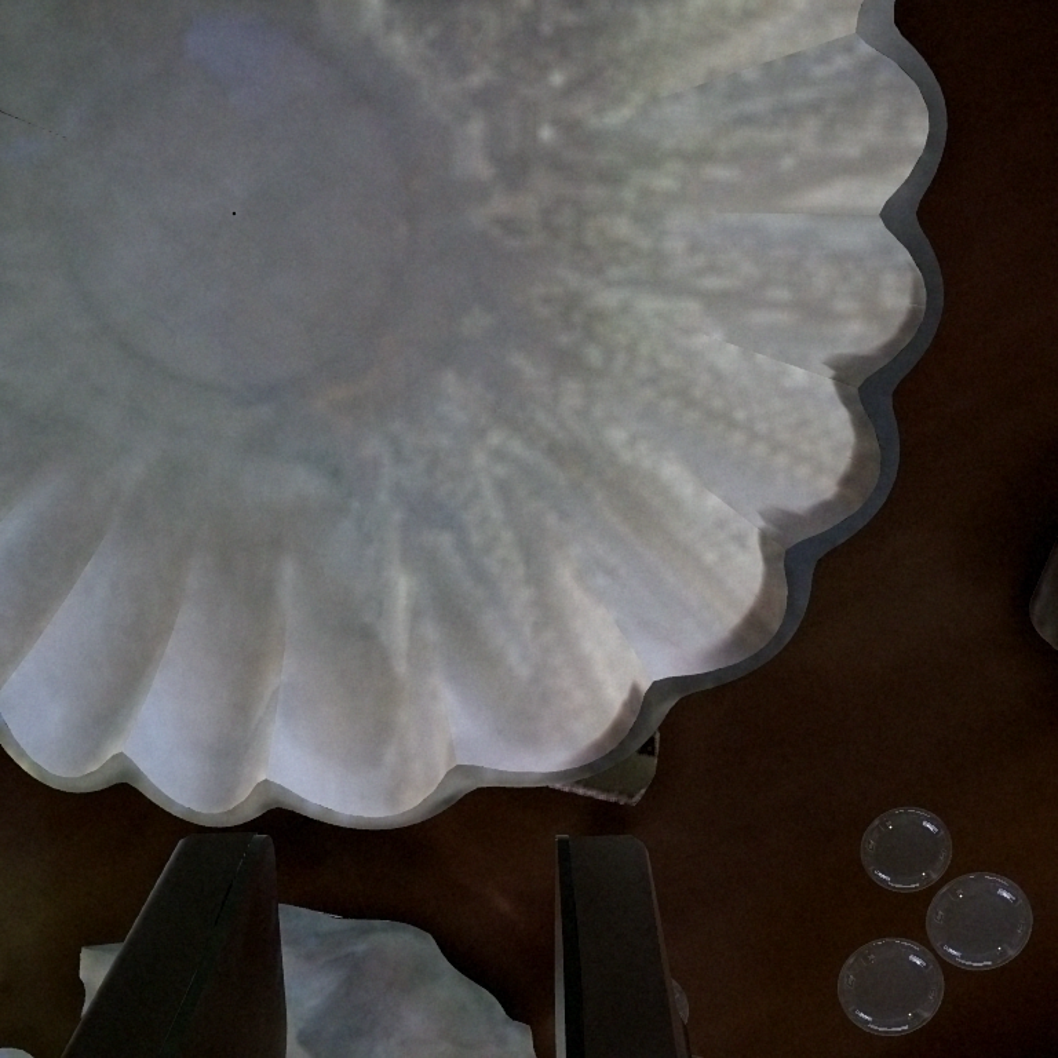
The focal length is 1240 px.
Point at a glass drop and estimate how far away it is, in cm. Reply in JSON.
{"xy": [905, 835], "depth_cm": 21.3}
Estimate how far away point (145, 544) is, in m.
0.176
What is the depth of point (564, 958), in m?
0.080
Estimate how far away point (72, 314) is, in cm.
18.7
